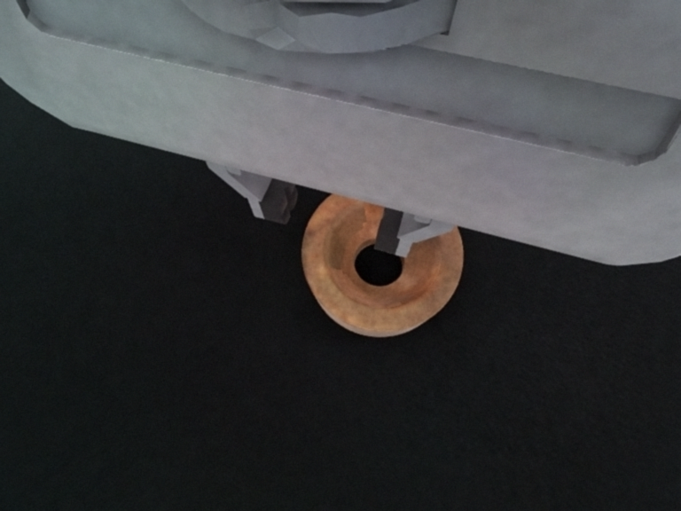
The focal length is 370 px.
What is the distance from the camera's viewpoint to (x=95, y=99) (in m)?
0.107

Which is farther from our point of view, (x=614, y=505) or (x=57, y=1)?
(x=614, y=505)

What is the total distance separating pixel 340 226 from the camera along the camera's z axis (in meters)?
0.188

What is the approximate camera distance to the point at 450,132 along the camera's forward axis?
0.080 metres

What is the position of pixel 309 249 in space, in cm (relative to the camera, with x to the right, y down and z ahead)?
(-1.5, -0.3, 17.7)

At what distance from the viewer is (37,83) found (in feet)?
0.356

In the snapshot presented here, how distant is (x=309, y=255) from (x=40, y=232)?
17.3 cm

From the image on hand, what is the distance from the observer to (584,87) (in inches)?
2.59

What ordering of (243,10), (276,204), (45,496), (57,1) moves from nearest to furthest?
1. (243,10)
2. (57,1)
3. (276,204)
4. (45,496)

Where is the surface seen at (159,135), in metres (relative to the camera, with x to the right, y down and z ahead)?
(-0.056, -0.037, 0.113)

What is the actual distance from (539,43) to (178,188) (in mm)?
214

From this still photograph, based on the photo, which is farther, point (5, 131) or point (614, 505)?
point (5, 131)

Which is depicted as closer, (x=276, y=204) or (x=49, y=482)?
(x=276, y=204)

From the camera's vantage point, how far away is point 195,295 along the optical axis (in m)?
0.206

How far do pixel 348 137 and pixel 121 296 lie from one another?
7.08 inches

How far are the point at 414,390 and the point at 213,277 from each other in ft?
0.414

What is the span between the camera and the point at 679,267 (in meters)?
0.199

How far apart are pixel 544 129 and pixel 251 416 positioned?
0.178m

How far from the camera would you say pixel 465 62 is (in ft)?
0.224

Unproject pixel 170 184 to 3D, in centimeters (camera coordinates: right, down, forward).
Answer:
(-10.6, -4.5, 22.8)

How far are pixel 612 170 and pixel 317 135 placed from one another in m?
0.066

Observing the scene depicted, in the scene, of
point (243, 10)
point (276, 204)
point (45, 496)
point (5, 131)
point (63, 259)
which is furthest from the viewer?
point (5, 131)

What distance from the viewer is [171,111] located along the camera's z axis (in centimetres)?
10.2
